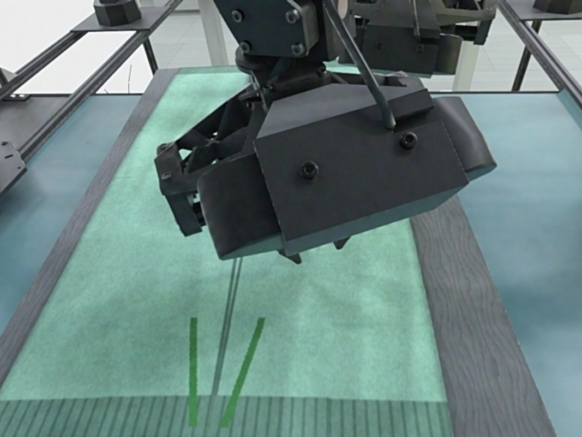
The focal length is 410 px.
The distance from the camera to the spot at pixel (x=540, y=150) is 56.9 centimetres.
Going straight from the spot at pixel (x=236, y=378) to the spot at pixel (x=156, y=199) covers 20.1 centimetres.
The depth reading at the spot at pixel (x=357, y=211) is 11.5 centimetres.
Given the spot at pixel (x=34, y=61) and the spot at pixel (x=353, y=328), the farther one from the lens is the spot at pixel (x=34, y=61).
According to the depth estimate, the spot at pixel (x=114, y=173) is 43.6 centimetres from the camera.
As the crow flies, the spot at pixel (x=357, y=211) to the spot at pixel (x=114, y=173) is 38.3 centimetres.
